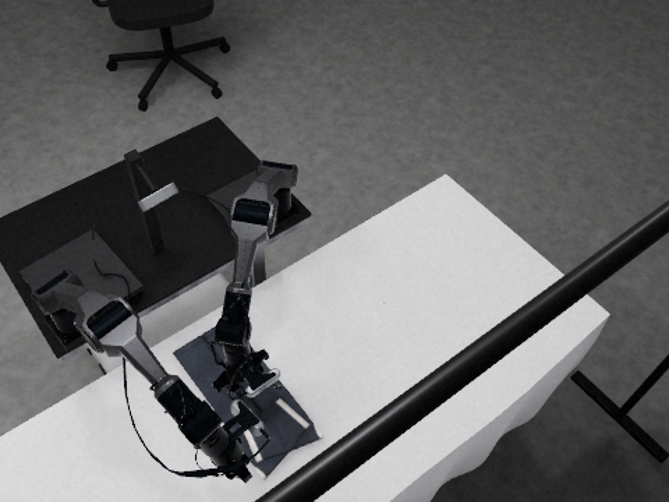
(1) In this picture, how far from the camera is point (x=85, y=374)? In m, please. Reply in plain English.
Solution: Close to 2.48 meters.
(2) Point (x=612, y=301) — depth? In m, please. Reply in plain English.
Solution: I'd estimate 2.78 meters.
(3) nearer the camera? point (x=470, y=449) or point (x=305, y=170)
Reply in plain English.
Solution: Point (x=470, y=449) is in front.
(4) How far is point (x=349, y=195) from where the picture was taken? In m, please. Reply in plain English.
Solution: About 3.06 meters.
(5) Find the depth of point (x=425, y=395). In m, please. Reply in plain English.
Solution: Approximately 0.52 meters.
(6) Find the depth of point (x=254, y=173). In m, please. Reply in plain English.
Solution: Approximately 1.91 meters.
